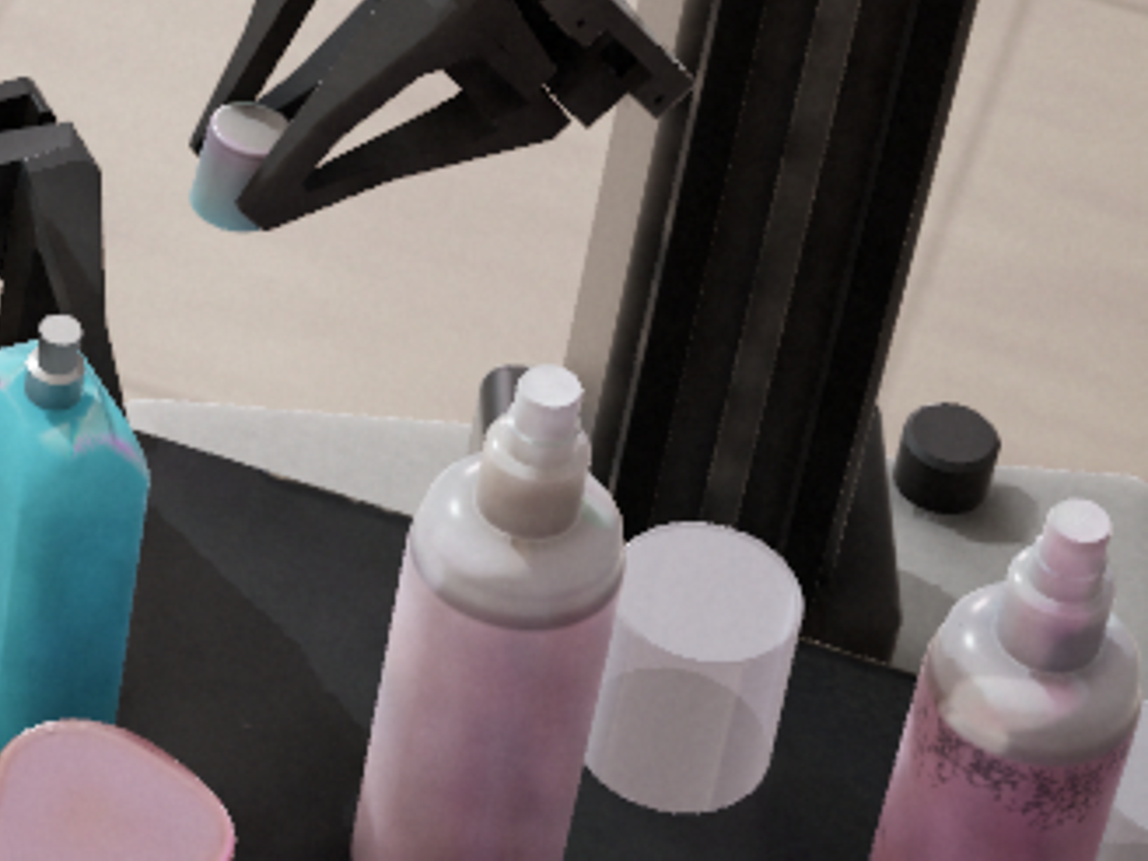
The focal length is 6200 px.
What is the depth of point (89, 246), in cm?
154.5
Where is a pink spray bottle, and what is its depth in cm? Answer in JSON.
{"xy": [995, 768], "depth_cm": 143.1}
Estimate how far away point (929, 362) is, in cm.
287.2
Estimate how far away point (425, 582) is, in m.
1.45
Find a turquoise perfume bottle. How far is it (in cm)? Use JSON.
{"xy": [29, 519], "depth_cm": 147.2}
